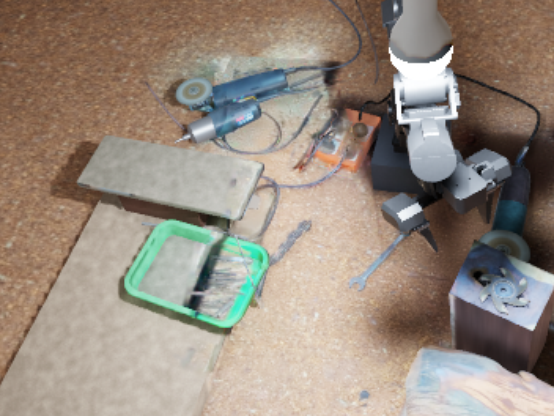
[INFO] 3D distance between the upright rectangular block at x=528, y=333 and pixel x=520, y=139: 0.60 metres.
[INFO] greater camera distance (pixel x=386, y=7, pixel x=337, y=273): Pixel x=337, y=273.
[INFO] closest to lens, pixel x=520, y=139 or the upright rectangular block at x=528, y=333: The upright rectangular block at x=528, y=333.
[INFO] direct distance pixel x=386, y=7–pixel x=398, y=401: 0.66 metres.
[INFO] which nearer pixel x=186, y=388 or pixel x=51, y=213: Pixel x=186, y=388.
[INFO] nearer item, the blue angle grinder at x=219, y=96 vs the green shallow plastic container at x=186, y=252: The green shallow plastic container.
